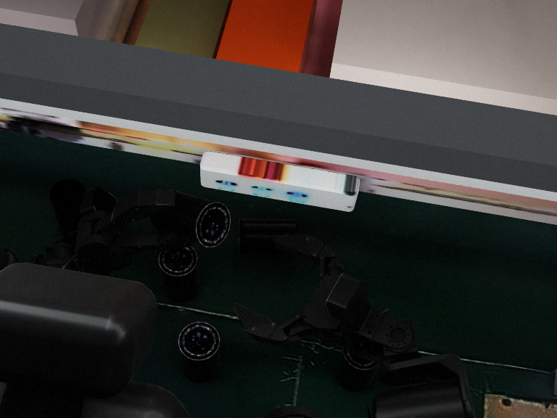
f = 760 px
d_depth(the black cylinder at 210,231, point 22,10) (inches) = 12.1
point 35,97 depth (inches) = 18.7
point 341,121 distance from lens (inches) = 17.9
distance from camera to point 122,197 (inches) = 54.2
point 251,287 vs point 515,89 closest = point 515,89
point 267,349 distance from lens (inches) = 48.6
